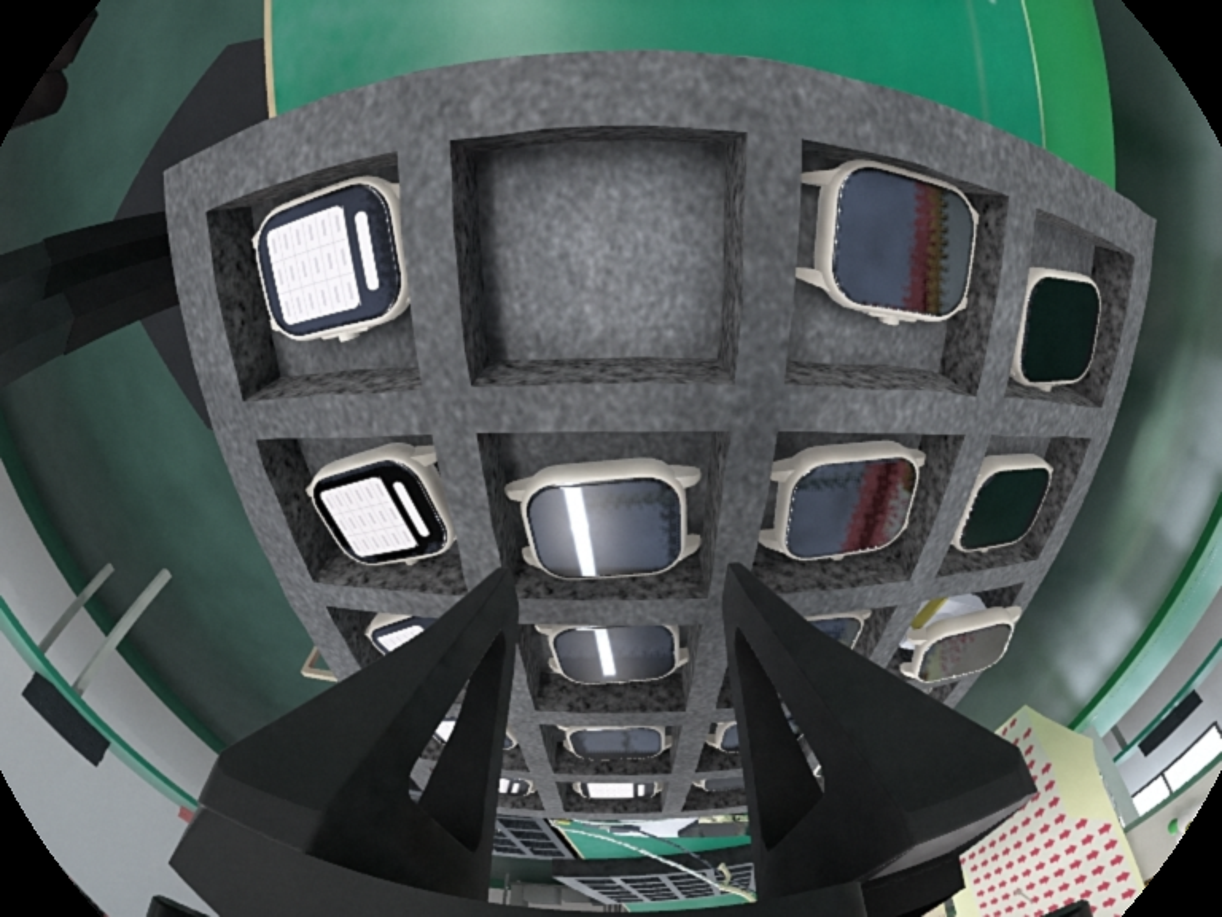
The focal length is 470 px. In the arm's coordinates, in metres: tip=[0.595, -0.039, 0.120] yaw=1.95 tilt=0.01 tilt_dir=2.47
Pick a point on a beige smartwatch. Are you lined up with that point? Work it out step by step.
Beige smartwatch: pixel (599, 538)
Spot straight below the gripper: (619, 515)
Error right in the picture ≈ -0.006 m
Error up in the picture ≈ -0.009 m
Picture right, in the arm's axes = (cos(yaw), sin(yaw)) = (cos(1.95), sin(1.95)) = (-0.370, 0.929)
Picture up, in the arm's axes = (-sin(yaw), cos(yaw)) = (-0.929, -0.370)
Move = error right * picture right + error up * picture up = -0.006 * (-0.370, 0.929) + (-0.009) * (-0.929, -0.370) = (0.011, -0.002) m
New position = tip + move = (0.595, -0.039) + (0.011, -0.002) = (0.606, -0.041) m
Length of the move = sqrt(0.011^2 + (-0.002)^2) = 0.011 m
Lined up (within 0.02 m)? 0.011 < 0.02, so yes
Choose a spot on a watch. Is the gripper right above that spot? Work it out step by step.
Watch: pixel (403, 511)
Spot straight below the gripper: (619, 515)
Error right in the picture ≈ -0.065 m
Error up in the picture ≈ 0.002 m
Picture right, in the arm's axes = (cos(yaw), sin(yaw)) = (cos(1.95), sin(1.95)) = (-0.370, 0.929)
Picture up, in the arm's axes = (-sin(yaw), cos(yaw)) = (-0.929, -0.370)
Move = error right * picture right + error up * picture up = -0.065 * (-0.370, 0.929) + 0.002 * (-0.929, -0.370) = (0.022, -0.061) m
New position = tip + move = (0.595, -0.039) + (0.022, -0.061) = (0.617, -0.100) m
Length of the move = sqrt(0.022^2 + (-0.061)^2) = 0.065 m
Lined up (within 0.02 m)? 0.065 >= 0.02, so no
